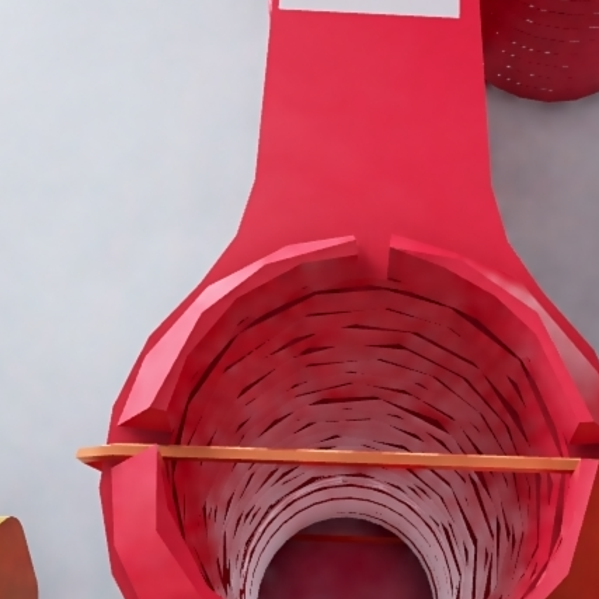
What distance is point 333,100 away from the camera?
74 mm

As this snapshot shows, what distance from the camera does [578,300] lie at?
154 mm

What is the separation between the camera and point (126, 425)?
0.061 metres

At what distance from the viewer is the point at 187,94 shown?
7.10 inches

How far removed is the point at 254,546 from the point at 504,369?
2.46 inches

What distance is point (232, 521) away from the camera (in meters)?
0.094

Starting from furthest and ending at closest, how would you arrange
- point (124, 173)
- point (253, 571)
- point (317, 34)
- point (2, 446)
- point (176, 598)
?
point (124, 173), point (2, 446), point (253, 571), point (317, 34), point (176, 598)

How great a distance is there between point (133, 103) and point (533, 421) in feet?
0.452

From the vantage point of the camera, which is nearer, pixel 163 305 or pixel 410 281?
pixel 410 281

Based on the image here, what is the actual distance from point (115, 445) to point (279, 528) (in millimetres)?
71

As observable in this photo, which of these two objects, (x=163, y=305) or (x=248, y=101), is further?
(x=248, y=101)

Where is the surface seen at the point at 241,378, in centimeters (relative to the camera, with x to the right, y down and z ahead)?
(-0.5, 0.7, 7.2)

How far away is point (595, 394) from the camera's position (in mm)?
58

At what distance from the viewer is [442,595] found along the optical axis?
12.3cm

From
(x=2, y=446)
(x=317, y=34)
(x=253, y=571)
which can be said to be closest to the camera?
(x=317, y=34)

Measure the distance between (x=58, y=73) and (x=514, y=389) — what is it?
0.149m

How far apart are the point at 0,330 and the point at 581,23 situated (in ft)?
0.407

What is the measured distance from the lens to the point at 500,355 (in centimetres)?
6.5

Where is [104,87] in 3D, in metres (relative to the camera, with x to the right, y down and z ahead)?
(-0.042, -0.046, 0.182)

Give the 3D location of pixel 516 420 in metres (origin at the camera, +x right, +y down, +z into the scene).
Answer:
(0.018, 0.010, 0.068)

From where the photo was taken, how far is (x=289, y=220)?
0.068 metres

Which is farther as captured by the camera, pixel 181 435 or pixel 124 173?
pixel 124 173

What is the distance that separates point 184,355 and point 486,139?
0.033 metres
